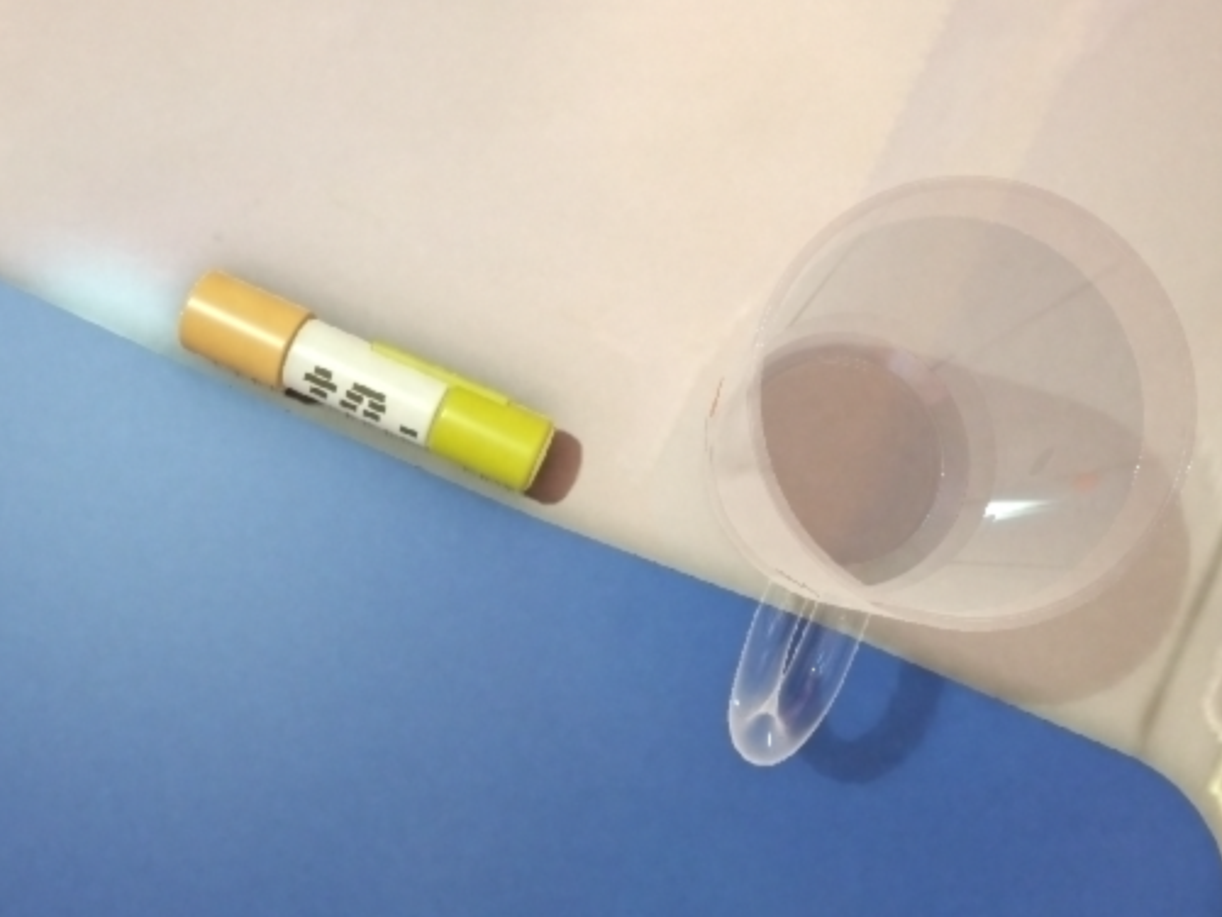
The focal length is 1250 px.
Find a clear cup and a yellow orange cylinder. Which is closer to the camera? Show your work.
Clear cup: at (989, 415), depth ≈ 22.9 cm
Yellow orange cylinder: at (293, 335), depth ≈ 30.4 cm
Comparison: 22.9 < 30.4
Closer to the camera: clear cup
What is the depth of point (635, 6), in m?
0.337
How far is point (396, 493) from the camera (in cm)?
31.9
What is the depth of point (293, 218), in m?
0.327
